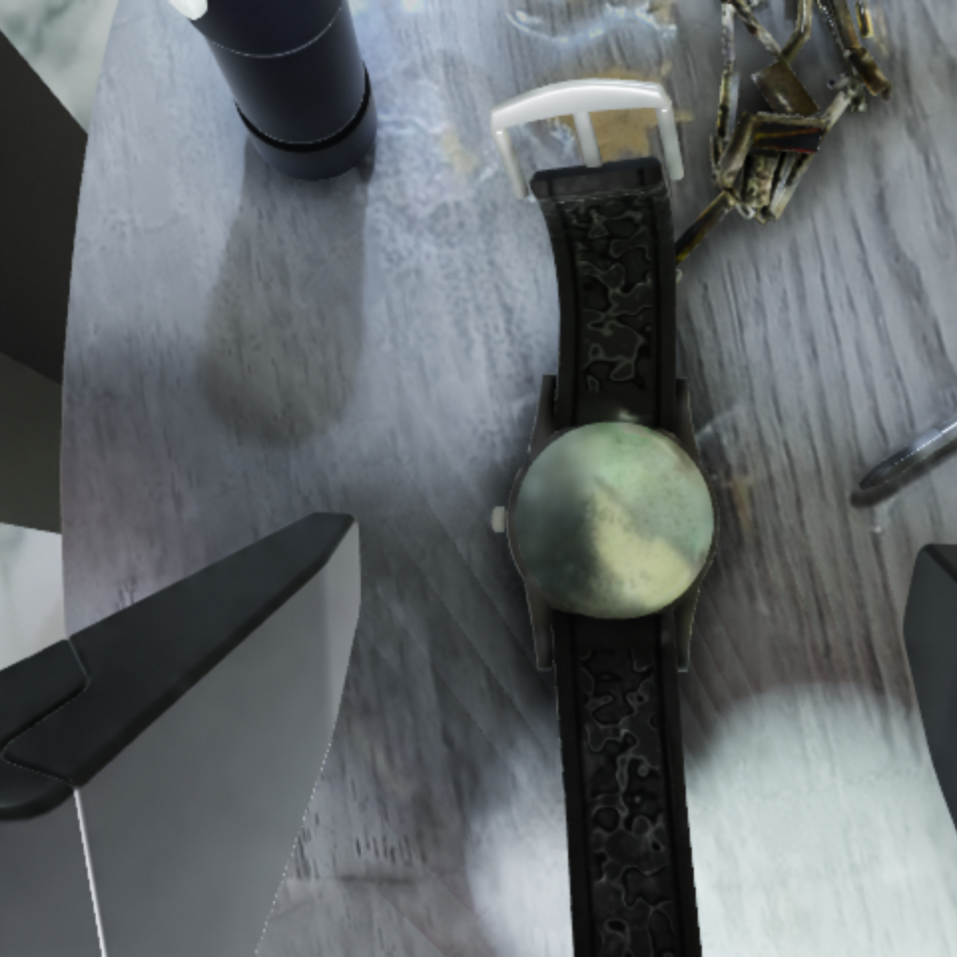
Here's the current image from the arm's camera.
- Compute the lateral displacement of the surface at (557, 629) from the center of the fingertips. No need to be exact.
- left by 1cm
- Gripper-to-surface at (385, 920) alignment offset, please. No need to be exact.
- left by 4cm; down by 12cm
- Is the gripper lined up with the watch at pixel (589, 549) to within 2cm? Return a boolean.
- false
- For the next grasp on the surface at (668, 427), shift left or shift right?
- right
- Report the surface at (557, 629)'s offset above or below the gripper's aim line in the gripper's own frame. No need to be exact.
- down by 6cm
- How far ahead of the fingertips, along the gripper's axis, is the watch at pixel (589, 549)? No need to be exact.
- 10cm
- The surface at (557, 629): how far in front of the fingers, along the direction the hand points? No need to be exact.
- 9cm
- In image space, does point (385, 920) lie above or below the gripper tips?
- below
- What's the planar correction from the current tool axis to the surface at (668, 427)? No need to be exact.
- right by 1cm; down by 3cm
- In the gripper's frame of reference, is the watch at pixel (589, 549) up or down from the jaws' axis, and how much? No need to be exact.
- down by 5cm
